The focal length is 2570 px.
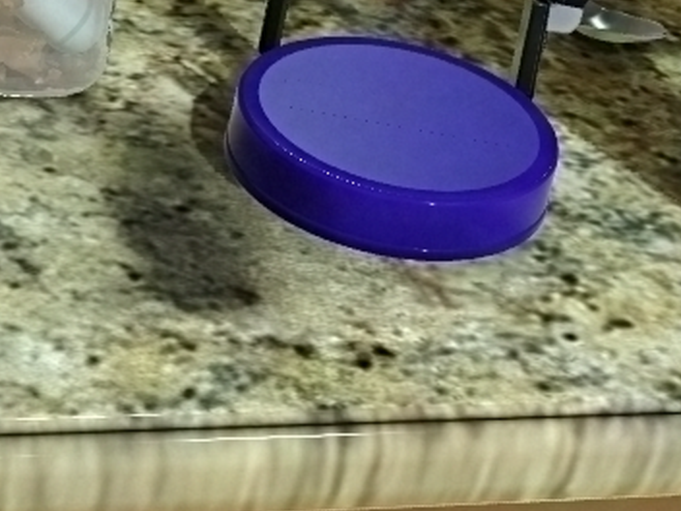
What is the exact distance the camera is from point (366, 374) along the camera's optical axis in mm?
785

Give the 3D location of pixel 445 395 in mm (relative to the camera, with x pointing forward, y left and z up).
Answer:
(784, -32, -43)

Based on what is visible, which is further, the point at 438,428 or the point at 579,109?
the point at 579,109

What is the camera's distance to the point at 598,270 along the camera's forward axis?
0.86 metres

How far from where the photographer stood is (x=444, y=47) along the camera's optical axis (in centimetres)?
98.2

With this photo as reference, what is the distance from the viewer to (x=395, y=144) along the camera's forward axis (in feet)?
2.83

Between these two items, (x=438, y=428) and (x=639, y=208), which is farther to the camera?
(x=639, y=208)

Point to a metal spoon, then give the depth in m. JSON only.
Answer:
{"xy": [610, 26], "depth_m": 1.020}

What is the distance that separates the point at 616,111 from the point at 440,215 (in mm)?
150

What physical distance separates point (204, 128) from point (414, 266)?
0.326 ft

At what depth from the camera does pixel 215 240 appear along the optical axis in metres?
0.83

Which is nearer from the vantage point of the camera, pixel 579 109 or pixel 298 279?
pixel 298 279

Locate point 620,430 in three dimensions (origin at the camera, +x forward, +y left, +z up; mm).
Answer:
(795, -86, -54)

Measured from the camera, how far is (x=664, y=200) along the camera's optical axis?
3.001ft

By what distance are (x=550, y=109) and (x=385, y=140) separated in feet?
0.37

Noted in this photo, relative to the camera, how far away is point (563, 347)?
2.690 feet

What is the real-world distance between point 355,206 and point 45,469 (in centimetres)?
16.0

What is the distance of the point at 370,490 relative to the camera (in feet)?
2.54
